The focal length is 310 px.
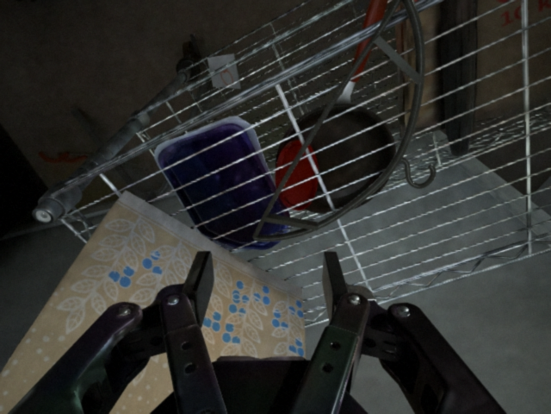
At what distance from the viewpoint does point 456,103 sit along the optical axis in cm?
57.8

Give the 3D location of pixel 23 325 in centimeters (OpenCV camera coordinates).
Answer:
(-80.3, 37.7, 100.2)

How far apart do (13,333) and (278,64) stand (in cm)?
129.1

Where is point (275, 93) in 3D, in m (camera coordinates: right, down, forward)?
(0.002, -0.466, 1.295)

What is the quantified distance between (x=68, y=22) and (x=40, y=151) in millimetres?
577

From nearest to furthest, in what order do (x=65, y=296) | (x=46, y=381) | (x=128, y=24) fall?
1. (x=46, y=381)
2. (x=65, y=296)
3. (x=128, y=24)

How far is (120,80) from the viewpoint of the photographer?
4.085ft

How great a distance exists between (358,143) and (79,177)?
1.724ft

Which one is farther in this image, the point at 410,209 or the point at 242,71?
the point at 242,71

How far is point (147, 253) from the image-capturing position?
36.4 centimetres

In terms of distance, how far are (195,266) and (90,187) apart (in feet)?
5.254

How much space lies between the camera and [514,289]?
26.69 inches

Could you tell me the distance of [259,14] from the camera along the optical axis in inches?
44.74

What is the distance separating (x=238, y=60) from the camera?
59.0cm

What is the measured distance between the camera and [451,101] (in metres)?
0.585

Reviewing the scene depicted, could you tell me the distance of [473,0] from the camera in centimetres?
48.6

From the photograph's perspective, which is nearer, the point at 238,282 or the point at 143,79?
the point at 238,282
